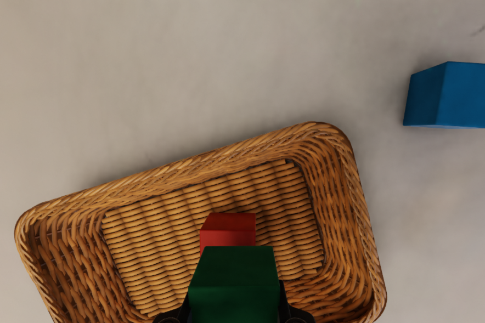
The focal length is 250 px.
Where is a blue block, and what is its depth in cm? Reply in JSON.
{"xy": [445, 95], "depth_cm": 20.4}
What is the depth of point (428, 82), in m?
0.220
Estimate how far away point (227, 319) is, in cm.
13.8
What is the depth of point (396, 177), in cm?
26.7
